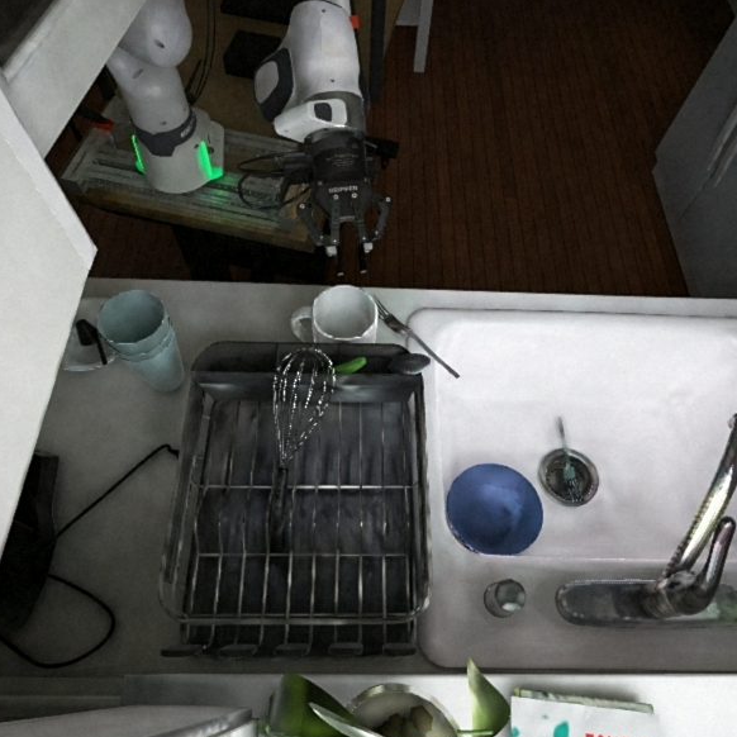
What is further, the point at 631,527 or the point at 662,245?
the point at 662,245

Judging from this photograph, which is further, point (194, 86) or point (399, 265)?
point (399, 265)

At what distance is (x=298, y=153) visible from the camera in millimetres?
768

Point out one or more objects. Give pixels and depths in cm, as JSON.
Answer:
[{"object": "sponge pack", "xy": [599, 735], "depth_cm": 43.5}, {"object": "potted orchid", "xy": [314, 722], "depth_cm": 37.0}, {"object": "white mug", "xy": [340, 310], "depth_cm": 87.0}, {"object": "silver faucet", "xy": [694, 611], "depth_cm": 64.7}, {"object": "light blue cup", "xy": [134, 312], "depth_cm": 80.3}, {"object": "metal whisk", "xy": [274, 537], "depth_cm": 74.4}]

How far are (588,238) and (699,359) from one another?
1.39 meters

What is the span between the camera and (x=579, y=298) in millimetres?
1008

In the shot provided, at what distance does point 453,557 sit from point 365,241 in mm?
456

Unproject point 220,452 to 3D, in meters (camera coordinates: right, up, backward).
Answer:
(-0.220, -0.126, -0.835)

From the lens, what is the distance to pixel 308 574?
2.484 ft

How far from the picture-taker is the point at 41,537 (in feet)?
2.44

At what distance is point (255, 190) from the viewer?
122.8 cm

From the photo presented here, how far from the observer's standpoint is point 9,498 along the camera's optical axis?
0.33 metres

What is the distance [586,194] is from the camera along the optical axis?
239.1 centimetres

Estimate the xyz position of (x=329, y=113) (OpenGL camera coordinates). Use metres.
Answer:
(-0.049, 0.324, -0.720)

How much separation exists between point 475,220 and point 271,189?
1267 mm

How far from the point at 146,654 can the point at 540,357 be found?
781 millimetres

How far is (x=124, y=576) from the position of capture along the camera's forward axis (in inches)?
29.89

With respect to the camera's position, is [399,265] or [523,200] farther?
[523,200]
